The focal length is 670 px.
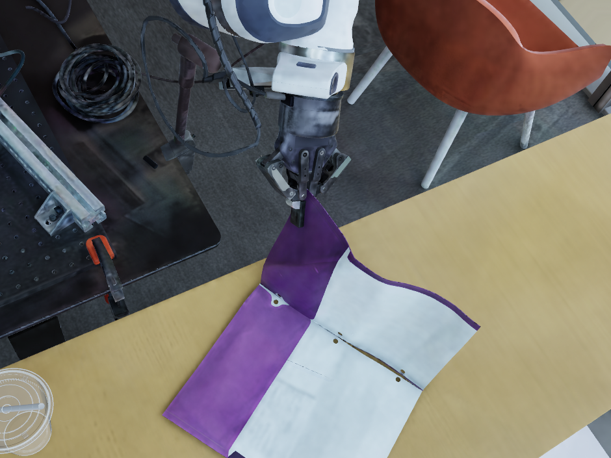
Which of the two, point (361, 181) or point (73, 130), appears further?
point (361, 181)

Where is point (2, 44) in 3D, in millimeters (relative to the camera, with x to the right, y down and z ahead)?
(-513, -312, 1176)

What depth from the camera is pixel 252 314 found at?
1.001 meters

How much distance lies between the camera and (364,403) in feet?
3.170

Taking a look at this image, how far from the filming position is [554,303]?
1.105 m

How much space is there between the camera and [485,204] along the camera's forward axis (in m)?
1.183

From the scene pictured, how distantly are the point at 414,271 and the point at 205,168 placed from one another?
1.054 meters

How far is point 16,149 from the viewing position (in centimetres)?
102.9

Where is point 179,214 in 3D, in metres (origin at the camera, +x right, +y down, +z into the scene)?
(-0.198, -0.023, 1.077)

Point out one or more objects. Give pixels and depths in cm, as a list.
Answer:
- black cable coil (67, 73): 115.1 cm
- chair (469, 65): 161.8 cm
- aluminium bars (88, 209): 101.1 cm
- purple file holder (343, 414): 95.4 cm
- metal bracket (56, 206): 100.8 cm

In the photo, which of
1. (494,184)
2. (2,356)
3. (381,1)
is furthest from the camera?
(381,1)

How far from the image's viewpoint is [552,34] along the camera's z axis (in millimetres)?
1859

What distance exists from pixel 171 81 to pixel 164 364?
20.10 inches

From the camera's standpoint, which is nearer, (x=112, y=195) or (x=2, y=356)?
(x=112, y=195)

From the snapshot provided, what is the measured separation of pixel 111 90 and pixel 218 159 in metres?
0.881

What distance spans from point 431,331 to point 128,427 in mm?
424

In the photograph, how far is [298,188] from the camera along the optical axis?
0.847 metres

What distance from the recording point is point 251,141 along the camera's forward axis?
6.817ft
